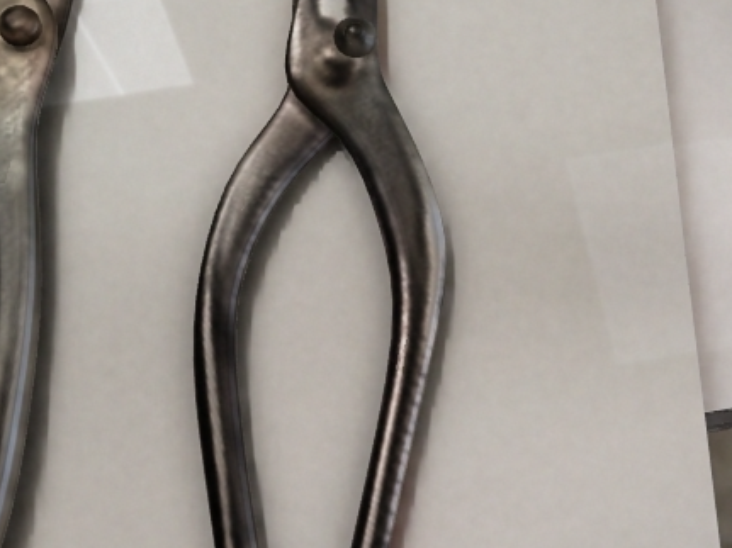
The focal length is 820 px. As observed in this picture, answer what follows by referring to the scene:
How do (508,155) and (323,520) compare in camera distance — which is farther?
(508,155)

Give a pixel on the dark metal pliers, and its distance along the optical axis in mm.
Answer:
(28, 31), 216 mm

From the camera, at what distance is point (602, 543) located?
0.205 m

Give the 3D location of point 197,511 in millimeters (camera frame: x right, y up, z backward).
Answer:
(-42, -58, -204)

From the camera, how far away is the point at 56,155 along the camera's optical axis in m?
0.223

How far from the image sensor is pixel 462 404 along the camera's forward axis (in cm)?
21.2

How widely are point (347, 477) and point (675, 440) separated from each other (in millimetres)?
82

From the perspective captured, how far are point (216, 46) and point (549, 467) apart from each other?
0.476 feet

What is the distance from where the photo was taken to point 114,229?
219mm

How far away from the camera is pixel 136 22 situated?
23.3 cm

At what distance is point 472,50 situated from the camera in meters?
0.234

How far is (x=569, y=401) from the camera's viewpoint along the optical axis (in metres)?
0.213

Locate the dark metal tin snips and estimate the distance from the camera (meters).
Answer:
(347, 111), 0.219 meters

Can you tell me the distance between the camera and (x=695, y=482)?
20.9 centimetres

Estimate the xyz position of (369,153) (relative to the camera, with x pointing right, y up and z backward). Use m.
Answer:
(0.001, 0.032, -0.217)

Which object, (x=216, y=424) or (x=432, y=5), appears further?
(x=432, y=5)

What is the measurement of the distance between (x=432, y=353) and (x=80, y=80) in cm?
12.4

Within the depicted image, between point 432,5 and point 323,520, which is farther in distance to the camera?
point 432,5
